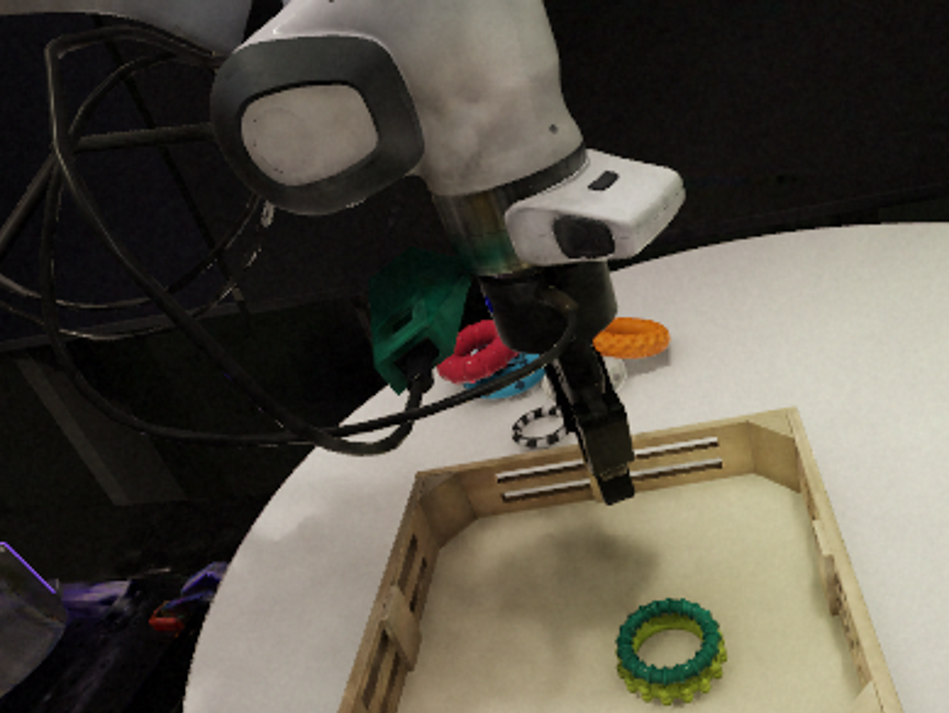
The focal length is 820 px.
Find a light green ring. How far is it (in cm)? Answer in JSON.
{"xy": [637, 684], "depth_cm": 48.6}
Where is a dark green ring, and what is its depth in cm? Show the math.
Pixel: (628, 631)
Edge pixels: (617, 650), (719, 633)
Apparent size = √((719 − 617)² + (650 − 633)²) = 103 px
Real size ≈ 6.1 cm
Distance = focal length × real size / apparent size = 820 × 6.1 / 103 = 48.6 cm
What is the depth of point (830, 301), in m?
0.834
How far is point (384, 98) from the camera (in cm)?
38.7
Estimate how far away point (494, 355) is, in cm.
81.4
